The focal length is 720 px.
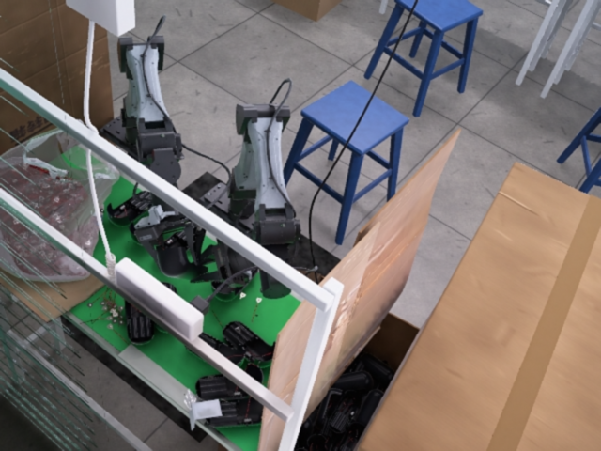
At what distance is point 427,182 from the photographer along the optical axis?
1.391m

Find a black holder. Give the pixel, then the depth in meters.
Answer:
(335, 425), 2.111 meters

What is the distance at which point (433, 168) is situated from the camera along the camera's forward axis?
1354 mm

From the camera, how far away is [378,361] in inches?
89.04

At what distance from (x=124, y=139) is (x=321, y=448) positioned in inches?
40.82

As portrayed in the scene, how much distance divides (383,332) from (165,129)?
1.079 meters

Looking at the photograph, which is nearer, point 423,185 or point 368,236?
point 368,236

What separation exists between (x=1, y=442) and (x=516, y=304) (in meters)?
1.514

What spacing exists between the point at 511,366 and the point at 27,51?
1.247 m

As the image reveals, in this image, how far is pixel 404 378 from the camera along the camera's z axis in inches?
56.14

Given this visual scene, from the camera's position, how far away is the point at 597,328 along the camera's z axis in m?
1.574

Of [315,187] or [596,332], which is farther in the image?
[315,187]

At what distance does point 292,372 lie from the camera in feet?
4.052

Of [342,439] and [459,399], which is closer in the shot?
[459,399]

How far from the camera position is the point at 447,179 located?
3.085 m

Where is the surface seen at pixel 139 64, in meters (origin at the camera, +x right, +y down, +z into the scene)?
(-0.329, -0.329, 1.463)

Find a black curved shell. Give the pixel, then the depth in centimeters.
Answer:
(175, 264), 137.1 centimeters

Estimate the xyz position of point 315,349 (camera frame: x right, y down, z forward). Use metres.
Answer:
(0.020, 0.167, 0.967)

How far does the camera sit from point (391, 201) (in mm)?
1208
